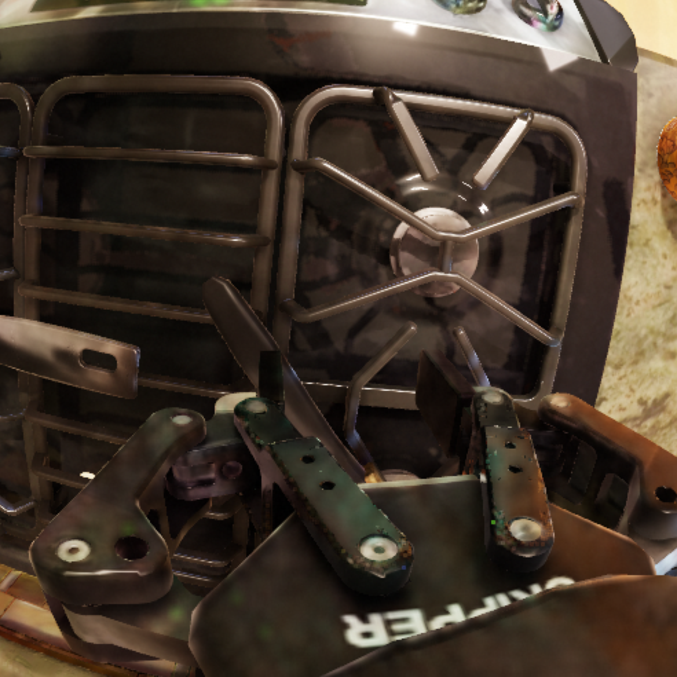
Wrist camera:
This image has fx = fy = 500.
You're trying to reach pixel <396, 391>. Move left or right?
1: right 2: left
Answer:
1
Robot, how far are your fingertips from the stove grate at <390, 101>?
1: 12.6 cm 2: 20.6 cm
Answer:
2
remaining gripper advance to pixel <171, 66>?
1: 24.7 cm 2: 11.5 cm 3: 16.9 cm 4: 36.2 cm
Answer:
1
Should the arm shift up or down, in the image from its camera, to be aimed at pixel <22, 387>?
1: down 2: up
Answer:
1
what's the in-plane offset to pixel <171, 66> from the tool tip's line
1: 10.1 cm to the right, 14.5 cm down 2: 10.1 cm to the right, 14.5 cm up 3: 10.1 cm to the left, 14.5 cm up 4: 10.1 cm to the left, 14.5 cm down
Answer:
3
